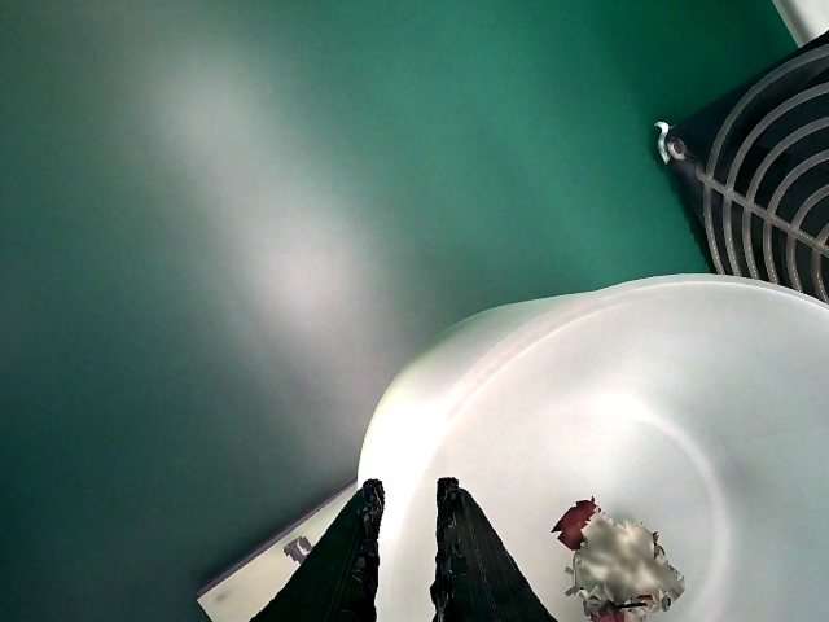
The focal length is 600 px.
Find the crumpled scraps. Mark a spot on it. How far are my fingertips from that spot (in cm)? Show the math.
Where the fingertips would meet: pixel (413, 514), depth ~ 9.6 cm
Crumpled scraps: pixel (610, 555), depth ~ 10.0 cm
Forward = object depth - fingertip depth = 10.0 - 9.6 = 0.4 cm
Right of the fingertips ~ 3.3 cm
Down from the fingertips ~ 0.8 cm
Straight-line distance = sqrt(forward**2 + right**2 + down**2) = sqrt(0.4**2 + 3.3**2 + 0.8**2) = 3.4 cm
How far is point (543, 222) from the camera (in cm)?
18.9
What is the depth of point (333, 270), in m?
0.18
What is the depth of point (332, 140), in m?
0.18
